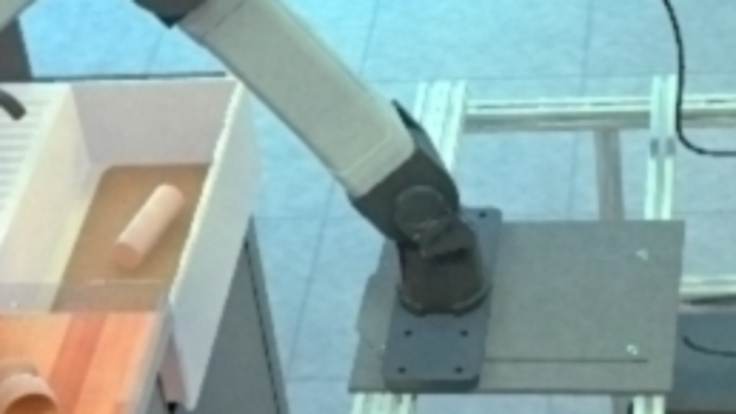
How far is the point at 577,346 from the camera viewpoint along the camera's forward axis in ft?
5.04

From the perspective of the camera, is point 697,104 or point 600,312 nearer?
point 600,312

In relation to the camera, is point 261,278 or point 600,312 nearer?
point 600,312

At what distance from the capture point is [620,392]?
150.2 cm

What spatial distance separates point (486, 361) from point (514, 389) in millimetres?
36

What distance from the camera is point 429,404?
2.43 metres

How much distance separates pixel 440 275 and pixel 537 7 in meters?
1.57

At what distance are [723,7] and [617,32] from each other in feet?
0.50

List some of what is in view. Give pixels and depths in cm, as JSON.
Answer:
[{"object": "wooden cup", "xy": [12, 404], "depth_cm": 163.0}, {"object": "pale wooden cylinder", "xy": [158, 204], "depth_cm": 197.3}]

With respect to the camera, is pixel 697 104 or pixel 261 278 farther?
pixel 261 278

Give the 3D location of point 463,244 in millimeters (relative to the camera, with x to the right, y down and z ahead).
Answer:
(66, 26, 1526)

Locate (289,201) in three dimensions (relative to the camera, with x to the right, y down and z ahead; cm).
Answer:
(-9.9, -0.7, 277.3)

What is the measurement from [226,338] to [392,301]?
43.0cm

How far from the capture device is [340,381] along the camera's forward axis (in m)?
2.48

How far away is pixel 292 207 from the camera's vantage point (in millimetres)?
2762

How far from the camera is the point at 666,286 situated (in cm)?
158.1

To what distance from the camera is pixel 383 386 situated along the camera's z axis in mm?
1535

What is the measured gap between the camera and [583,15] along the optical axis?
3043mm
